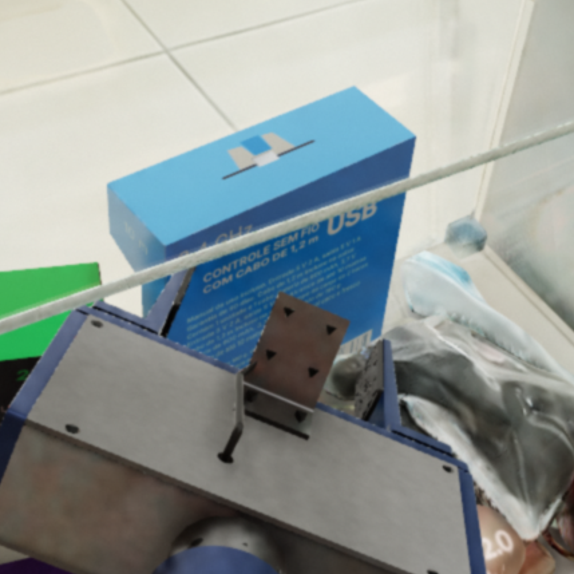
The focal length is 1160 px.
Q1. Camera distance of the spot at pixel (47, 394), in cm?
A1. Maybe 34.9 cm.

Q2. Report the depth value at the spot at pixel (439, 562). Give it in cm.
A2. About 35.5 cm.

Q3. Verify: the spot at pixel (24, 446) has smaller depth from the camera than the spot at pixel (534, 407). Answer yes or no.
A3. Yes

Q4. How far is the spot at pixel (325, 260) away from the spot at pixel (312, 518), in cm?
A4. Straight line: 32.9 cm.

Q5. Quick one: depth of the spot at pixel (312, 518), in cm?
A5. It's 34.8 cm away.

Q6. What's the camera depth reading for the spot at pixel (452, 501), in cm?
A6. 39.2 cm, roughly.

